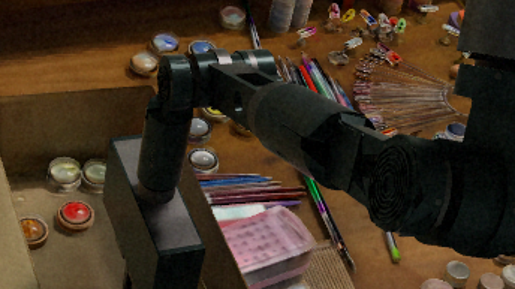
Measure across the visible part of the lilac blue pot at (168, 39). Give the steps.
Actual size ≈ 3.7 cm
Edge pixels: (151, 41), (179, 41)
Size in the image = 179 − 151 = 28 px
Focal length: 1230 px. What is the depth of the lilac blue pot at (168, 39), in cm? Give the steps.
Distance from the camera = focal length × actual size ÷ size in the image = 1230 × 3.7 ÷ 28 = 162.5 cm
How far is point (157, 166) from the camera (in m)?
1.057
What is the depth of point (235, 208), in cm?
131.3
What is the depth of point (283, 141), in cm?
82.4
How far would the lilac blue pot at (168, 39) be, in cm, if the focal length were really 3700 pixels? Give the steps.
Distance from the camera = focal length × actual size ÷ size in the image = 3700 × 3.7 ÷ 28 = 488.9 cm
